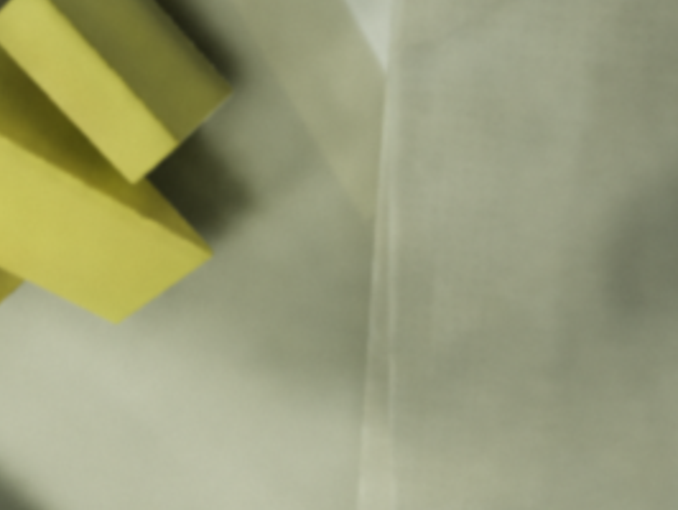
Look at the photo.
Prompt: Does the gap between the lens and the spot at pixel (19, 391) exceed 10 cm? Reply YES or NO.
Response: YES.

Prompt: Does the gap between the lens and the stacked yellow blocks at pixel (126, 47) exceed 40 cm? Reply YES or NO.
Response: NO.

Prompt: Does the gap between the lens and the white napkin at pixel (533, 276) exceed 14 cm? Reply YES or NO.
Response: YES.

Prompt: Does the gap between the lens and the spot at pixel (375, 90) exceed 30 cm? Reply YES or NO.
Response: NO.

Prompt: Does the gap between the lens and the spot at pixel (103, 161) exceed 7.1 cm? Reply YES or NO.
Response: YES.

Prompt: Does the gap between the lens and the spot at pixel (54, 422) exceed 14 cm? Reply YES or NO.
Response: YES.

